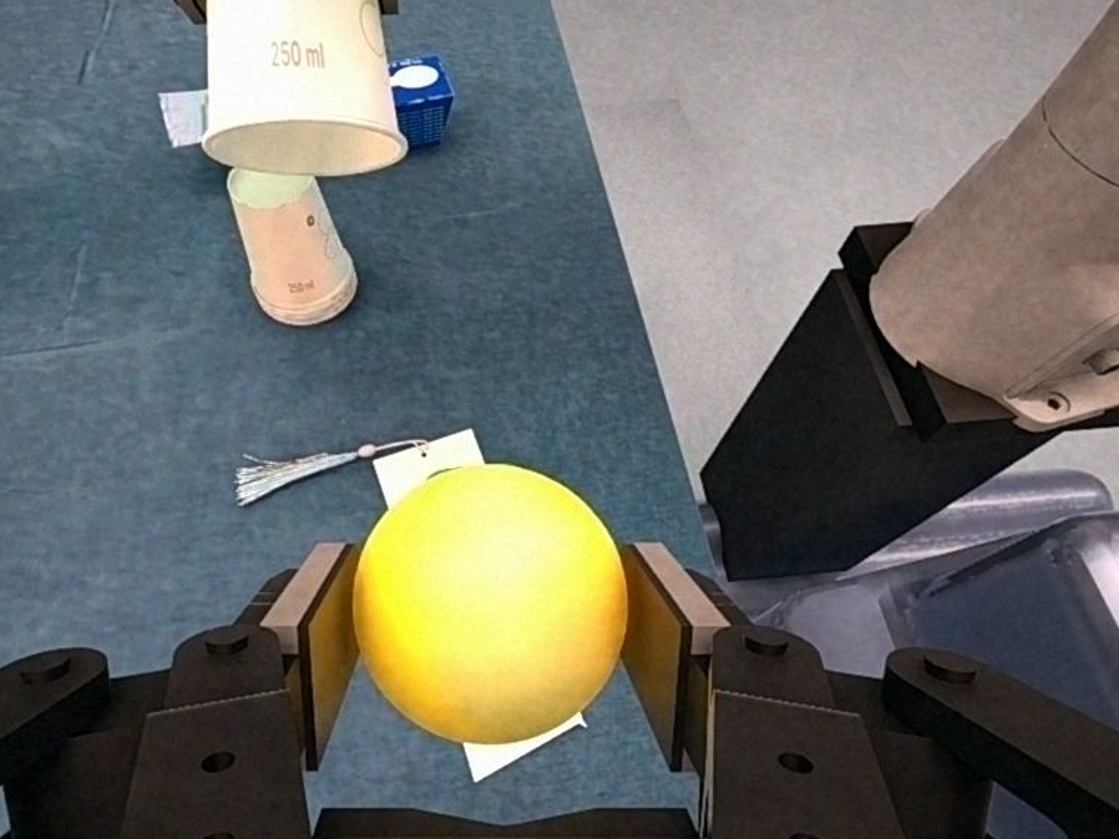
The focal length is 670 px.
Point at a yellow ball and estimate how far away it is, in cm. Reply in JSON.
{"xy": [505, 653], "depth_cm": 9.8}
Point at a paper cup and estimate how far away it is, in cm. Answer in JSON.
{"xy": [297, 248], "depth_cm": 43.4}
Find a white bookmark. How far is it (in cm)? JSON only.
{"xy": [391, 467], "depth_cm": 43.4}
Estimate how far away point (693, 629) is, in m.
0.088
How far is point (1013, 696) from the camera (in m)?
0.069
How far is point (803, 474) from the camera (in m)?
0.576
